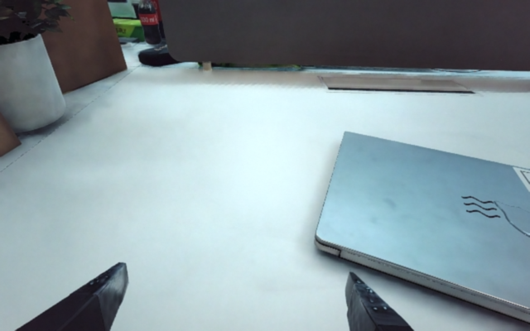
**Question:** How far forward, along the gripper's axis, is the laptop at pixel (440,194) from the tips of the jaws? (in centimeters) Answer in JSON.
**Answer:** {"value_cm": 17.5}

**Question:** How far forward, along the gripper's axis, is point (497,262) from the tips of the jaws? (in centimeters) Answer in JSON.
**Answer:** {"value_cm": 9.2}

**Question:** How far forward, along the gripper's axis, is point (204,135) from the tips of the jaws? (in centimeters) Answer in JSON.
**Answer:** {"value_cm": 32.8}

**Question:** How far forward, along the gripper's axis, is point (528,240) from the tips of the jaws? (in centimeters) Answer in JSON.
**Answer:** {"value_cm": 11.6}

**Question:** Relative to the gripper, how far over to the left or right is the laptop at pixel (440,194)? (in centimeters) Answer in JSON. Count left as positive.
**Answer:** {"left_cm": -21.6}

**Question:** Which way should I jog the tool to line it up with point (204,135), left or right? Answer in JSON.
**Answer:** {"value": "left"}

